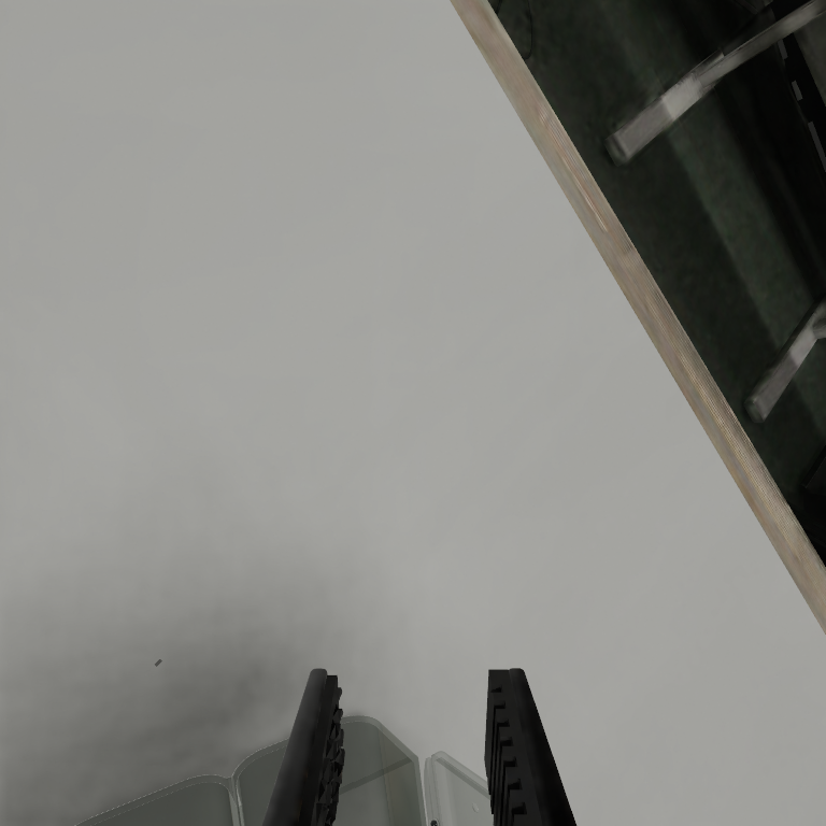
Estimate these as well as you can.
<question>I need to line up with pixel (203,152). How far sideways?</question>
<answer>86mm to the left</answer>
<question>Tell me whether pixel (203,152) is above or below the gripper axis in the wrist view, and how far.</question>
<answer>129mm up</answer>
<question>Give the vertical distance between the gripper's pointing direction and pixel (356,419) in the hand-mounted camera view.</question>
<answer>18mm up</answer>
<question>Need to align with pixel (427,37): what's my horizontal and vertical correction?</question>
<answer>6mm to the right, then 192mm up</answer>
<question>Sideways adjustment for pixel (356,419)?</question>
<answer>26mm to the left</answer>
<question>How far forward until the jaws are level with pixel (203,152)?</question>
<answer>154mm</answer>
